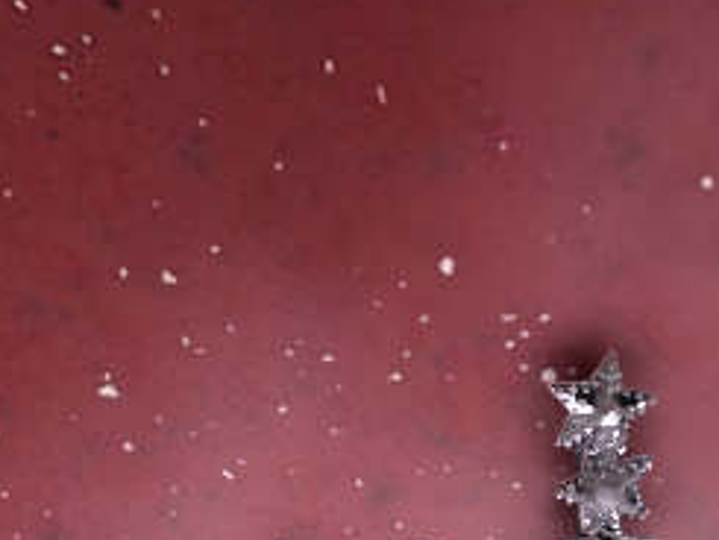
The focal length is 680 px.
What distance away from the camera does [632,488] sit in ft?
0.38

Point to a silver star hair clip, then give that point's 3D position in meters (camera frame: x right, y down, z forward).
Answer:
(597, 497), at (0.041, 0.040, 0.116)

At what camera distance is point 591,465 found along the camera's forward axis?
115 millimetres

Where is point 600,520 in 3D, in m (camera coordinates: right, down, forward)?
(0.043, 0.045, 0.118)

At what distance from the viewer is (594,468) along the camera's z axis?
0.12m

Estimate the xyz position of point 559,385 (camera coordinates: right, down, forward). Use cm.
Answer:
(3.3, 2.0, 11.3)

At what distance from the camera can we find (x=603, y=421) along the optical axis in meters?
0.11

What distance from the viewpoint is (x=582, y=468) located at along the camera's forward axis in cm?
11.7

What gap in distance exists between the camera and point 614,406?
111 mm

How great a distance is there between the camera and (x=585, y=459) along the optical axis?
0.12 m

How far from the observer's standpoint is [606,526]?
4.67 inches
